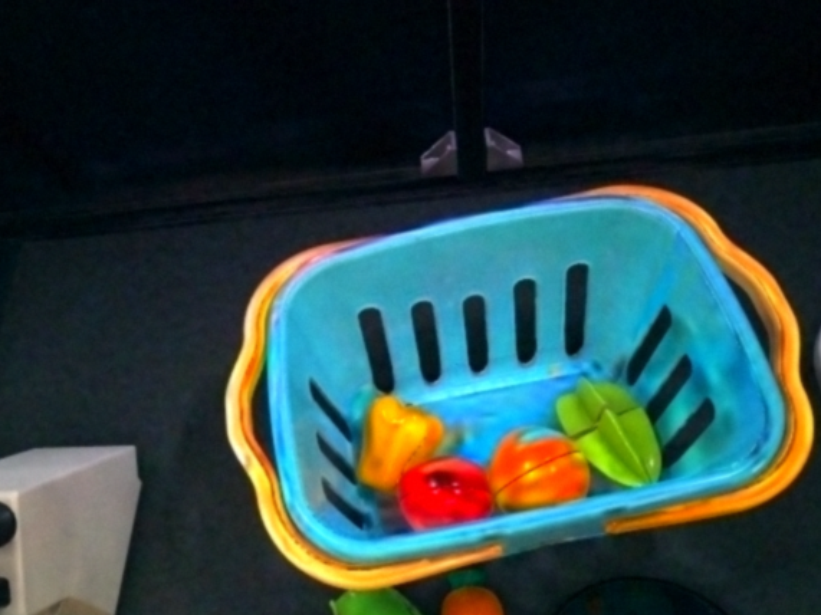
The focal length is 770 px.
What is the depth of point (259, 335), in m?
0.415
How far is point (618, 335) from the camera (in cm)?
49.4
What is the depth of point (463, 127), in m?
0.556
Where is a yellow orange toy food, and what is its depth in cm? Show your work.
Location: (386, 449)
Edge pixels: (373, 485), (401, 406)
Size in pixels = sqrt((401 - 373)**2 + (485 - 406)**2) = 84 px
True size ~ 5.0 cm
Depth = focal length * true size / size in pixels = 770 * 5.0 / 84 = 45.8 cm
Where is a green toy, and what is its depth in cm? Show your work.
Location: (607, 449)
Edge pixels: (599, 419), (658, 478)
Size in pixels = sqrt((658 - 599)**2 + (478 - 419)**2) = 83 px
True size ~ 4.6 cm
Depth = focal length * true size / size in pixels = 770 * 4.6 / 83 = 42.7 cm
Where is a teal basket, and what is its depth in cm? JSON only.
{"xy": [295, 322], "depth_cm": 43.5}
